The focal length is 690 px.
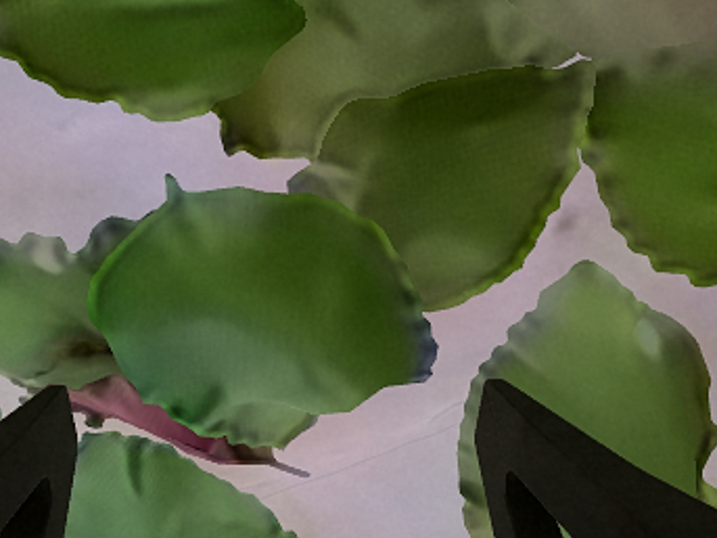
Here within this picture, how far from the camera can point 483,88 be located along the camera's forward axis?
11.9 cm

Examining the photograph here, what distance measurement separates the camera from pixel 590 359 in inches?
5.17

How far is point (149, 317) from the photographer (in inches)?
4.66

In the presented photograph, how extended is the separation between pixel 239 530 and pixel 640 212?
11.6 cm

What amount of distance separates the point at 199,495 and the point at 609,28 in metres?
0.139

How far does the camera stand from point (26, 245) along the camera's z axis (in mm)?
128

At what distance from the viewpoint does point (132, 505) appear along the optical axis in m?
0.168

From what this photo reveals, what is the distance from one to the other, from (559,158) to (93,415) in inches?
4.62

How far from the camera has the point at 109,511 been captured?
16.7 centimetres

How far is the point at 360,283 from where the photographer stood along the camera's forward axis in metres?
0.115

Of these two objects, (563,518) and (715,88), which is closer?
(563,518)

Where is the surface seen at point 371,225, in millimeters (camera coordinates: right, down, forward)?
(2, -7, 112)

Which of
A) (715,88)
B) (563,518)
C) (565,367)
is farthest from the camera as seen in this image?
(565,367)

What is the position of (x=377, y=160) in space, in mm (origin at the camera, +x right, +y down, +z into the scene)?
(3, -19, 123)

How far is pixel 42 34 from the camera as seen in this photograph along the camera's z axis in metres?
0.101

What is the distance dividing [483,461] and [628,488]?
3.9 cm

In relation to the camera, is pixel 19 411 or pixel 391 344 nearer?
pixel 19 411

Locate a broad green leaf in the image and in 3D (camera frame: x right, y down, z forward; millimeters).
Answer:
(241, 294), at (-20, 4, 117)
